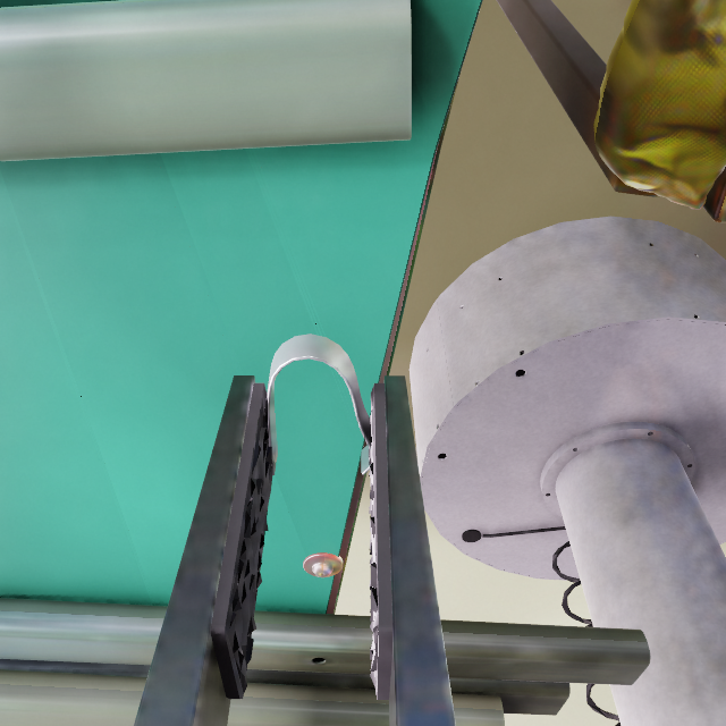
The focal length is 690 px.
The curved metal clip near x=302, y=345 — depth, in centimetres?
12.6 cm
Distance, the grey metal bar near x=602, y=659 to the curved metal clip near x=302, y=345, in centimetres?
23.4 cm
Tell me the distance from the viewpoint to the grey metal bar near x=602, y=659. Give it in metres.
0.288 m
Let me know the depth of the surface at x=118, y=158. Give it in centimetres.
15.9 cm
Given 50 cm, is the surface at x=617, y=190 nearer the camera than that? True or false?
true
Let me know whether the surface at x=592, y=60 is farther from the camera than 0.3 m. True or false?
true
